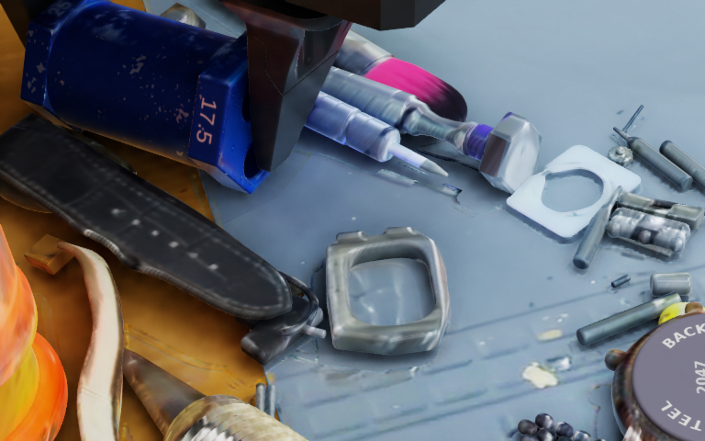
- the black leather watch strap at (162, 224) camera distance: 41cm
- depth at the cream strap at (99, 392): 37cm
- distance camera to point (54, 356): 39cm
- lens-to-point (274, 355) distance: 39cm
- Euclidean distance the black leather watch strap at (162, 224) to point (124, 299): 2cm
